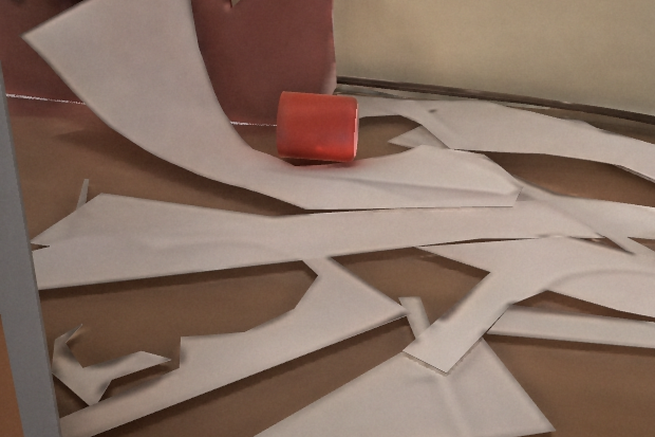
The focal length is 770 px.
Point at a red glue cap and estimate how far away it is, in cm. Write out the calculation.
Position in the image: (325, 121)
Edges: (276, 123), (358, 129)
Size in pixels = √((358 − 276)² + (129 − 123)²) = 82 px
True size ≈ 2.3 cm
Depth = focal length × true size / size in pixels = 770 × 2.3 / 82 = 21.6 cm
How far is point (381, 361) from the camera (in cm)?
14.4
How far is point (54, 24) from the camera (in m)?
0.218
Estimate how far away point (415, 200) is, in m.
0.201
